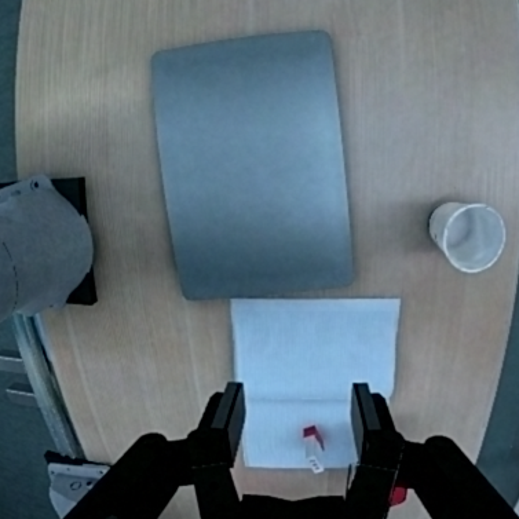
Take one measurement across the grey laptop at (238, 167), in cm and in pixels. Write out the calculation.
True size ≈ 21.1 cm
Endpoints: (162, 175), (343, 157)
Size in pixels = √((343 − 162)² + (175 − 157)²) = 182 px
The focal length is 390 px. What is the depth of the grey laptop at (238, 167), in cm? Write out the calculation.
Distance from the camera = focal length × true size / size in pixels = 390 × 21.1 / 182 = 45.2 cm
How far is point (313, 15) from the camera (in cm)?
39.8
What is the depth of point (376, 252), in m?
0.465
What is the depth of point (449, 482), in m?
0.100
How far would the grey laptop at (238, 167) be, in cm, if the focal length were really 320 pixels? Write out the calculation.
Distance from the camera = focal length × true size / size in pixels = 320 × 21.1 / 182 = 37.1 cm
